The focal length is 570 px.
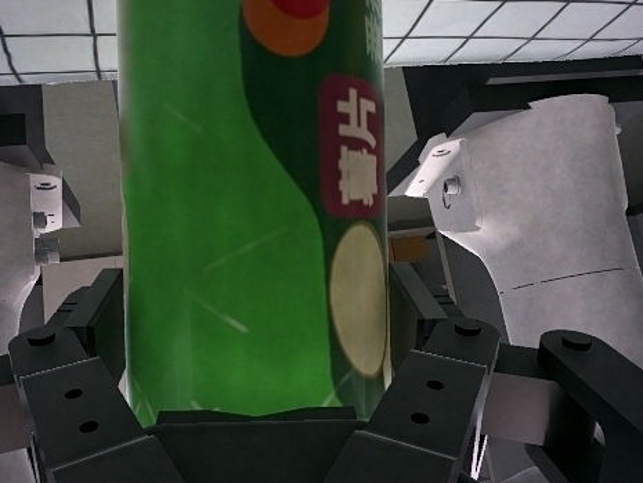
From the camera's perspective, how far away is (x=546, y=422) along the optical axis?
109 mm

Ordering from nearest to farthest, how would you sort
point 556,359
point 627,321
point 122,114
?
point 556,359, point 122,114, point 627,321

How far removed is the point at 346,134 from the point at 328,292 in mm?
33

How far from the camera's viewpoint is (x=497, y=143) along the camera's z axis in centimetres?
47.8

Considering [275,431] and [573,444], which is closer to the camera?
[275,431]

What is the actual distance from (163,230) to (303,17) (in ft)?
0.17

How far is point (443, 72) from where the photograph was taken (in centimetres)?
52.1

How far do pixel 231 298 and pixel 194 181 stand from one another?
0.03 m

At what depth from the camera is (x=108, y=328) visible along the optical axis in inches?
4.86

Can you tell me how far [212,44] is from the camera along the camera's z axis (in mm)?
111

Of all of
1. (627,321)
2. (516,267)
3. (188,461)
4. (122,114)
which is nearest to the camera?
(188,461)

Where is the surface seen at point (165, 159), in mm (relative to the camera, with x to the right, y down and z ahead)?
(-32, -17, 115)

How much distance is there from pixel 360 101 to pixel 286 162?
24 mm

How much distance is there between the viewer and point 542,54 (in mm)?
418

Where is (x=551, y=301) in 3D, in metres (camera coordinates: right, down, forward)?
(0.177, 0.046, 0.455)

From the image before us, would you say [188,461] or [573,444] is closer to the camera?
[188,461]

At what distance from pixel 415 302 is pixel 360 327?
14mm

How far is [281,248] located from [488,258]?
42.8cm

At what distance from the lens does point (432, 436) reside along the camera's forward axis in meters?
0.07

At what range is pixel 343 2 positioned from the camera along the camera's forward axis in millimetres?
120

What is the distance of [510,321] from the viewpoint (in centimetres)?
48.9

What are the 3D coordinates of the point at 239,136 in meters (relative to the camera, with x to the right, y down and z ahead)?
(-0.016, -0.021, 0.111)
